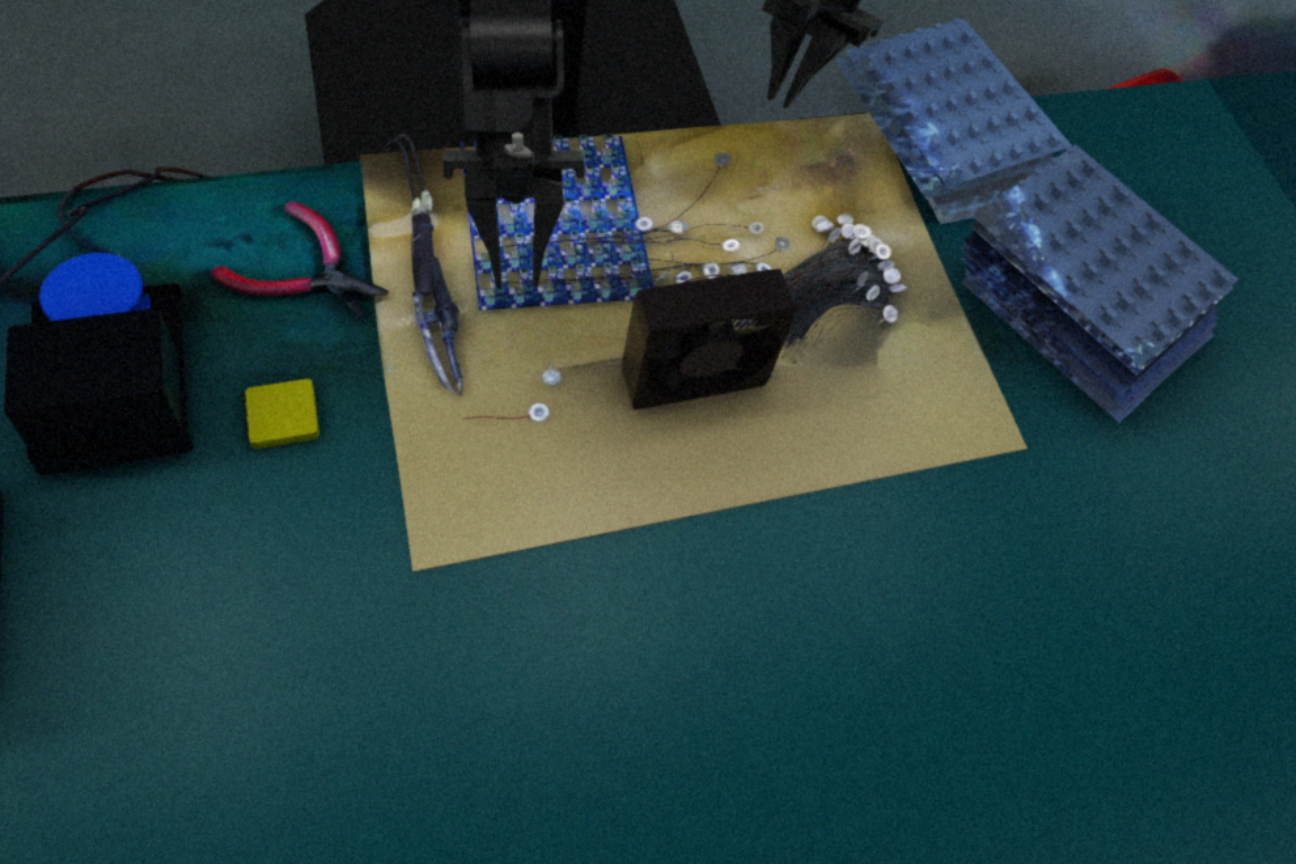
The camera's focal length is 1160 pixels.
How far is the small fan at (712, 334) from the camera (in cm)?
93.1
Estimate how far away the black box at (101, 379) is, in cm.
79.8
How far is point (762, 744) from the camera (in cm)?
82.1
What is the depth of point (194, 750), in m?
0.757
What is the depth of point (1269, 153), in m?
1.275
